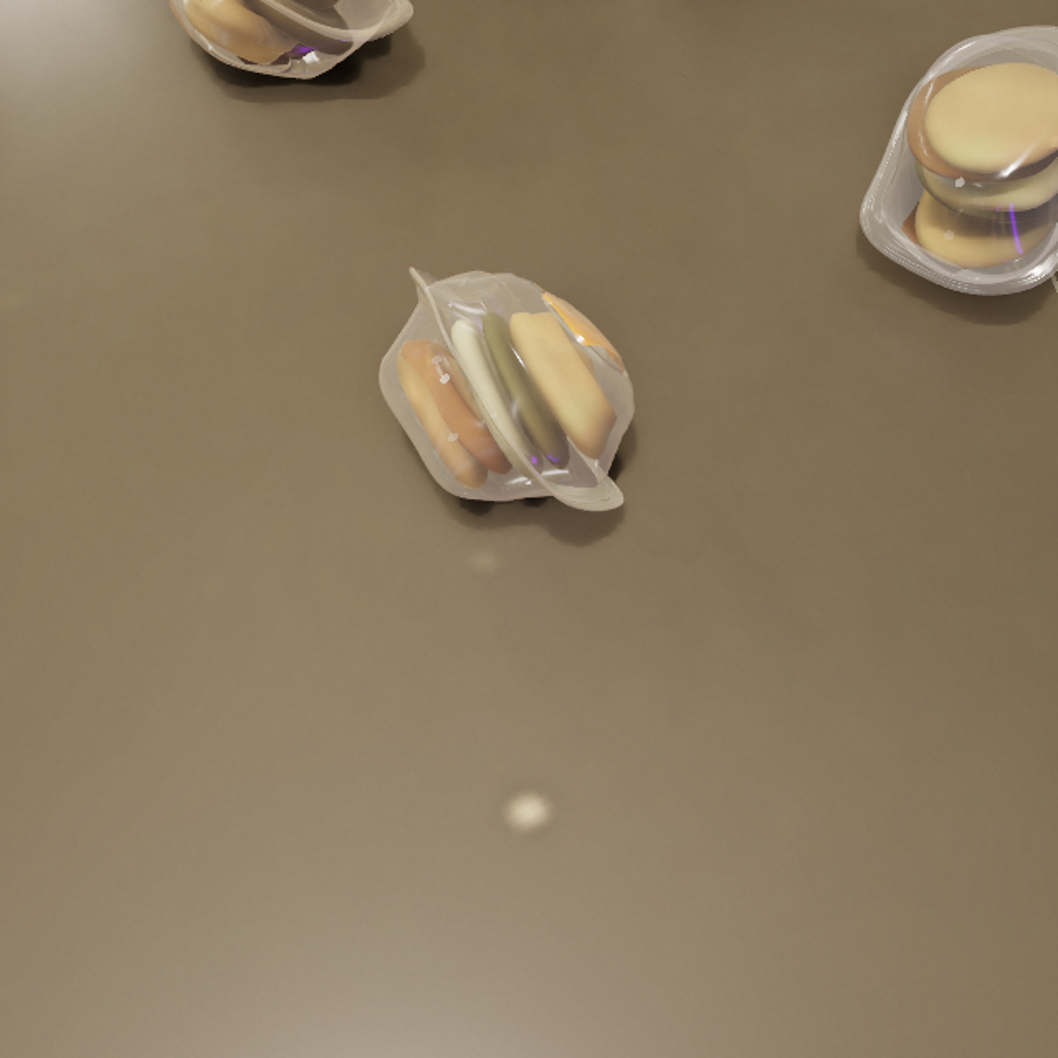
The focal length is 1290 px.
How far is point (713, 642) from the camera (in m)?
0.195
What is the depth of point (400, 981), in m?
0.172
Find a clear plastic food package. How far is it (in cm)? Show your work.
Location: (539, 407)
Edges: (378, 372), (632, 397)
Span in the image = √((632 - 378)² + (397 - 372)²) = 255 px
Actual span ≈ 3.8 cm
Distance from the camera = focal length · actual span / span in the image = 1290 · 3.8 / 255 = 19.2 cm
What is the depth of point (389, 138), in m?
0.245
